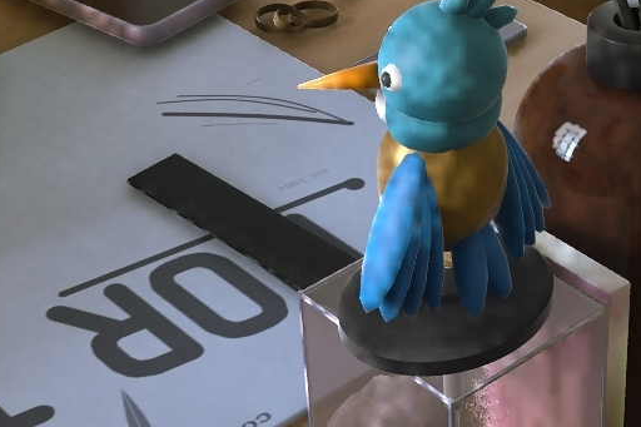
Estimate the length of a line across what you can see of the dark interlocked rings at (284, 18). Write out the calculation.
True size ≈ 4.1 cm
Edges: (254, 21), (339, 13)
Apparent size = sqrt((339 - 254)^2 + (21 - 13)^2) = 85 px
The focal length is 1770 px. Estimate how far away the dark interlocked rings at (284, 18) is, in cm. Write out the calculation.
Depth = focal length * true size / apparent size = 1770 * 4.1 / 85 = 85.4 cm
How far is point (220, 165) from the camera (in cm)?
74.9
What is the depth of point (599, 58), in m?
0.52
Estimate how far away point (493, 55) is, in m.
0.44
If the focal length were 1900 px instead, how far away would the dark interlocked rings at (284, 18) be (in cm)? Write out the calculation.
Depth = focal length * true size / apparent size = 1900 * 4.1 / 85 = 91.6 cm
